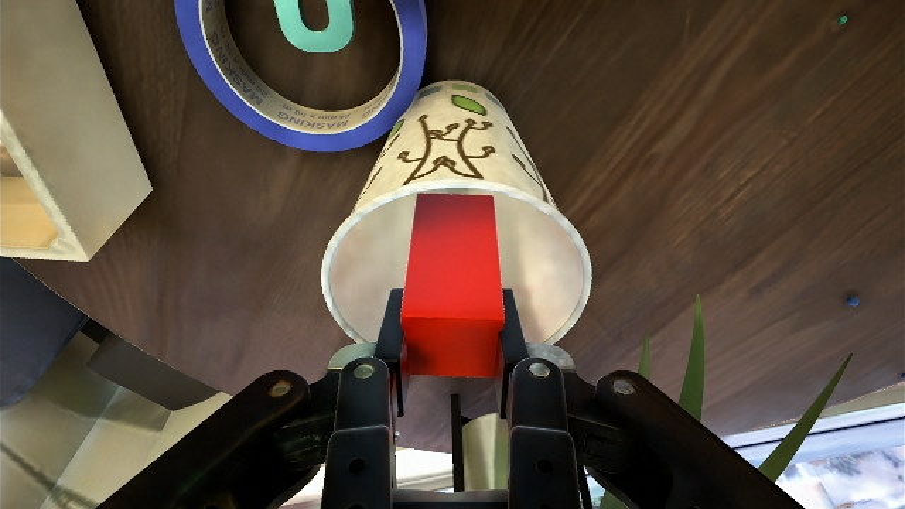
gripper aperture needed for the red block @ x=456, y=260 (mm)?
My estimate is 28 mm.
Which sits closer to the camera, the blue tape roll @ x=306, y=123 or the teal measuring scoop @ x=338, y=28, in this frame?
I'd say the teal measuring scoop.
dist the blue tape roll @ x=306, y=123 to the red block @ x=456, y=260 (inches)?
~4.7 in
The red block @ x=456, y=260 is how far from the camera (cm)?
It's about 14.0 cm away.
